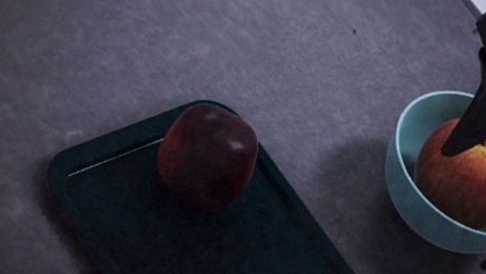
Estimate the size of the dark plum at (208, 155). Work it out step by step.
Real span ~ 6.5 cm
Edge pixels: (185, 202), (230, 112)
Apparent span = sqrt((230 - 185)**2 + (202 - 112)**2) = 101 px
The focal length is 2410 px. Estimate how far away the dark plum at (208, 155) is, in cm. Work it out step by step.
Depth = focal length * real span / apparent span = 2410 * 6.5 / 101 = 155.1 cm
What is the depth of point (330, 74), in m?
1.72
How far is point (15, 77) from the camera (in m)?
1.59
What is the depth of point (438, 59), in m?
1.77
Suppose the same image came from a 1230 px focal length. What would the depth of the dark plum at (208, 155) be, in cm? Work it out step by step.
Depth = focal length * real span / apparent span = 1230 * 6.5 / 101 = 79.2 cm
